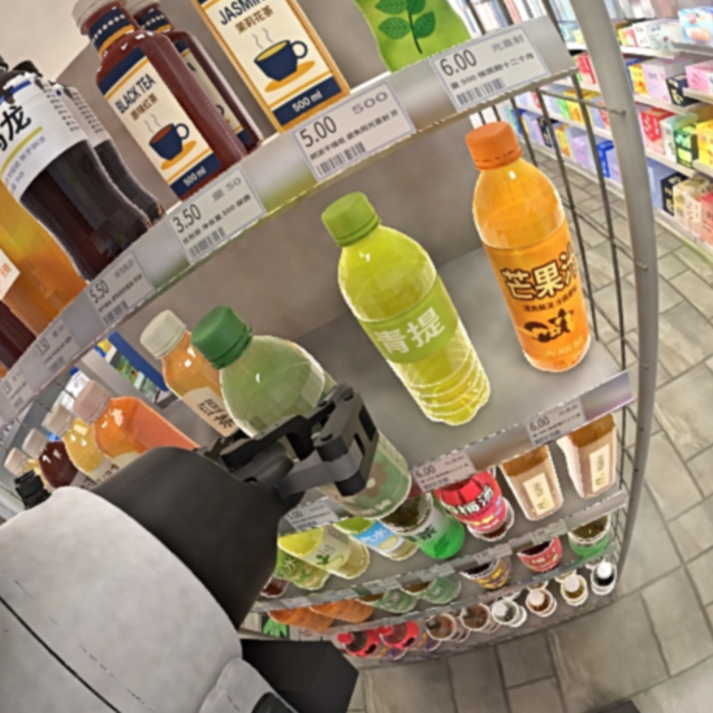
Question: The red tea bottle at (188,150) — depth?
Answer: Close to 24 cm.

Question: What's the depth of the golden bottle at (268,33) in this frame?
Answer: 19 cm, roughly.

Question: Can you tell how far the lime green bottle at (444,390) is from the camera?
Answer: It's 30 cm away.

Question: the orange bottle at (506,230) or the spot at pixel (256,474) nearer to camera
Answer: The spot at pixel (256,474), by the look of it.

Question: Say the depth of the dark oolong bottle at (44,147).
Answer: About 17 cm from the camera.

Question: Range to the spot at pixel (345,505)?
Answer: I'd estimate 29 cm.

